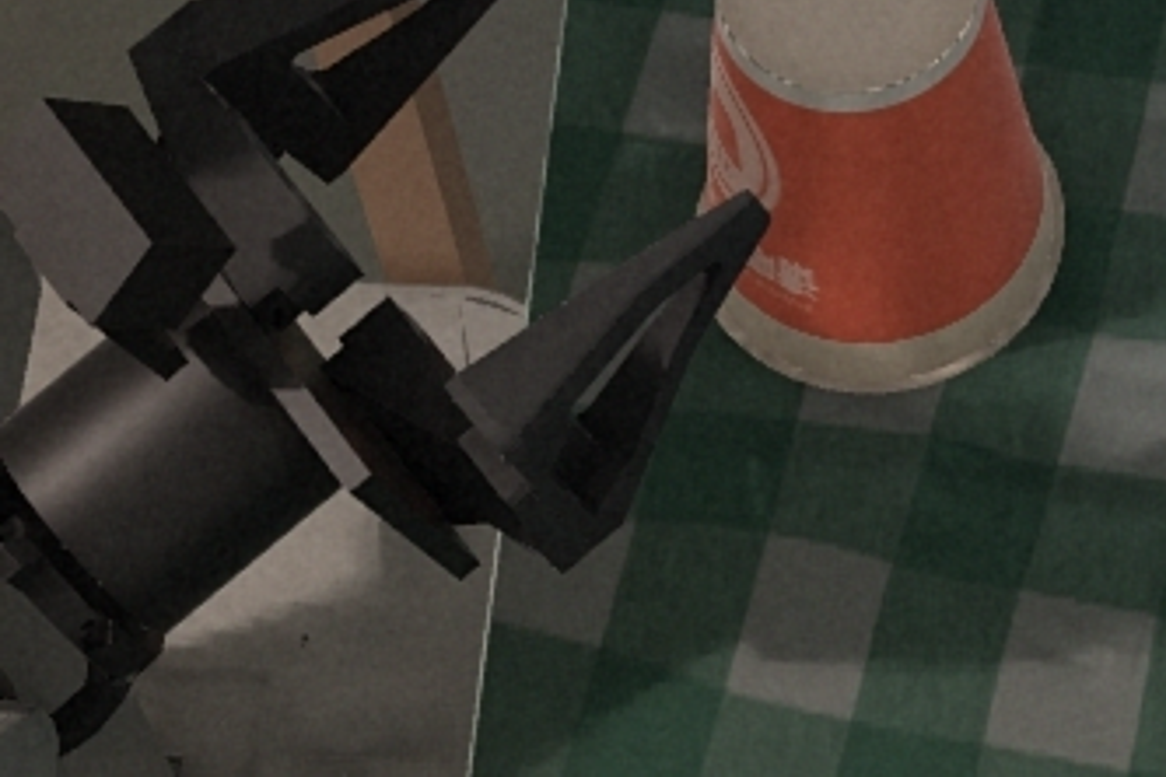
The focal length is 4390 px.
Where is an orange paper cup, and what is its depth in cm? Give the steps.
Pixel: (908, 190)
Endpoints: (707, 131), (1032, 131)
Size in pixels = 1032 - 707 = 325 px
Real size: about 7.7 cm
Depth = focal length * real size / size in pixels = 4390 * 7.7 / 325 = 104.0 cm
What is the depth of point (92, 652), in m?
0.91
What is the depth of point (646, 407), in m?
0.93
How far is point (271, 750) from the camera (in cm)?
152.6
